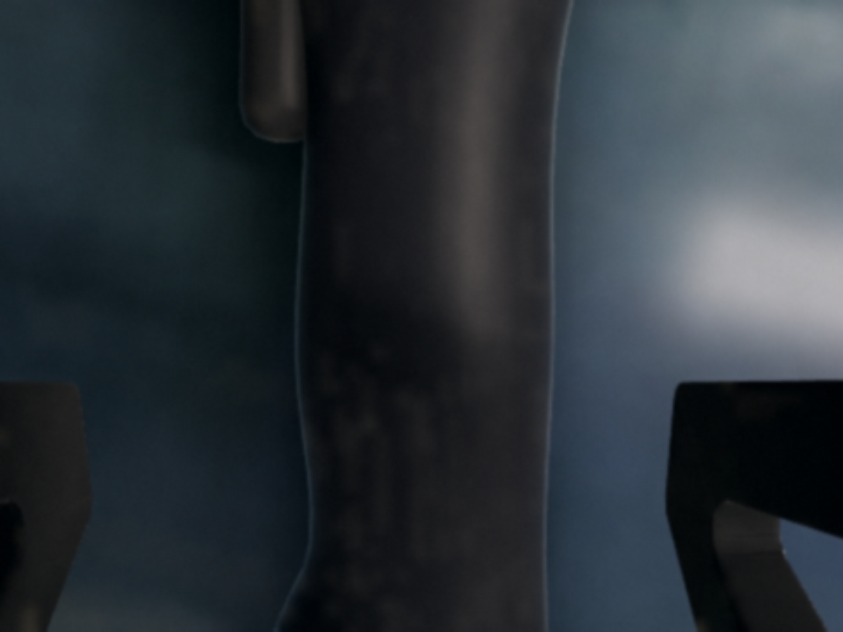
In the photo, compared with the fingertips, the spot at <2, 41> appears higher.
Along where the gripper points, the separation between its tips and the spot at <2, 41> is 8 cm.
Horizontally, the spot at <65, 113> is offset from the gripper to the left.
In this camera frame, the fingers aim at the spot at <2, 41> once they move up.
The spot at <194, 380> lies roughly 8 cm from the fingertips.
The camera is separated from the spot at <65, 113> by 15 cm.
